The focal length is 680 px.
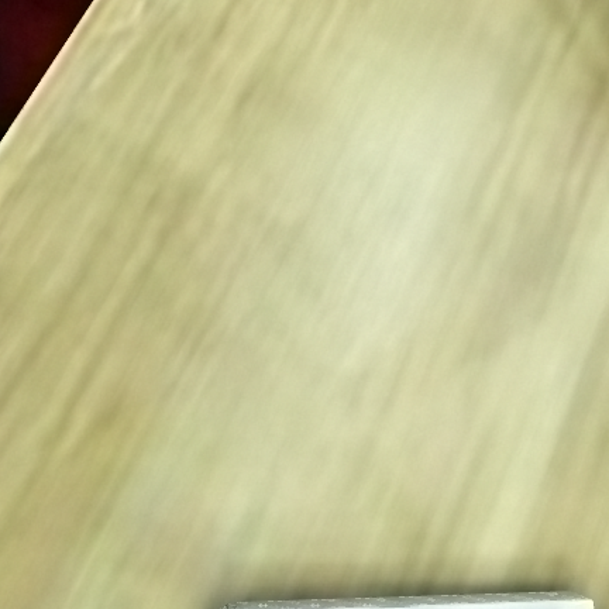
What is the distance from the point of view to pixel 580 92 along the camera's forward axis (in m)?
0.190

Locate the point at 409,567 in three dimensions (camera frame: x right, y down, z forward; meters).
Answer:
(0.026, 0.063, 0.159)

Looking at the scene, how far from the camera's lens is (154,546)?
15.4cm

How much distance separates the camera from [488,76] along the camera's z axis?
187 mm

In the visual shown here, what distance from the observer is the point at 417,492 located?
16.2 centimetres

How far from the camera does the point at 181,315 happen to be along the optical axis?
16.5cm

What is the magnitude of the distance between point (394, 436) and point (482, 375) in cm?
2.8

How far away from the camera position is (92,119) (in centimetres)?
17.3

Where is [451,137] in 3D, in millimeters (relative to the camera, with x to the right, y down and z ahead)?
(41, -45, 182)

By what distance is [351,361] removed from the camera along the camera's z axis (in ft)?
0.549

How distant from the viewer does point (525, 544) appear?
16.2cm

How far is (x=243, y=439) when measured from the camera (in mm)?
161

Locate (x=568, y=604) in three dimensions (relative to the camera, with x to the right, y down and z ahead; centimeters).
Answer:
(6.2, 7.0, 14.9)

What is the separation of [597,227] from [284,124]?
0.294ft
